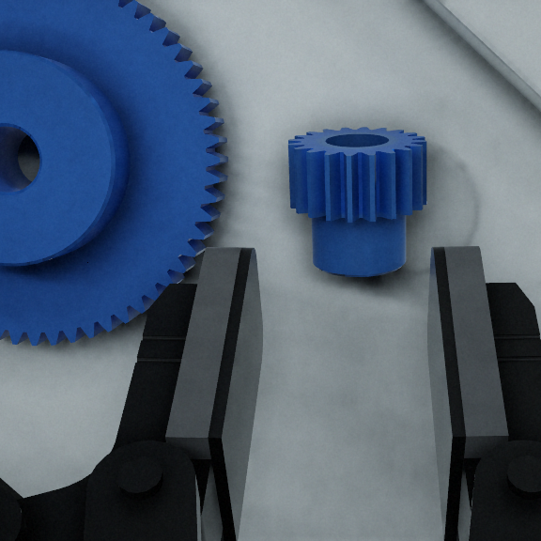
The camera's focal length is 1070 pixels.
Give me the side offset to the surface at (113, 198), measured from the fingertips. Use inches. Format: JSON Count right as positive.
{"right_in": -1.4}
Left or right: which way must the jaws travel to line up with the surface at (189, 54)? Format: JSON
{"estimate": "left"}
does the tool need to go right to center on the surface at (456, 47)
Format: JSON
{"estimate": true}
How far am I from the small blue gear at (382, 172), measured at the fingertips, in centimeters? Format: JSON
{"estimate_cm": 2.5}
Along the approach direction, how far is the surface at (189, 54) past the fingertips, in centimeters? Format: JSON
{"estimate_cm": 4.9}
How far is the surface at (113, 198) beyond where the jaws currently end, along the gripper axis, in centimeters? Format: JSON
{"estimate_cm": 2.2}
